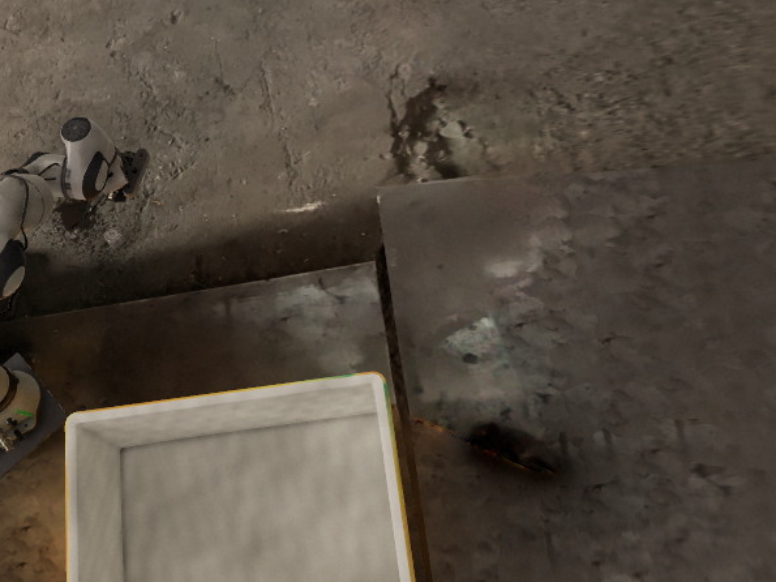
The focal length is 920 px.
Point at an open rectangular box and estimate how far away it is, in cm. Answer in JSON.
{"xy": [215, 553], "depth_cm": 216.6}
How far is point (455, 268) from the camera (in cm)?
237.0
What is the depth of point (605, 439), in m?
2.19
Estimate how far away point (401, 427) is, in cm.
224.6
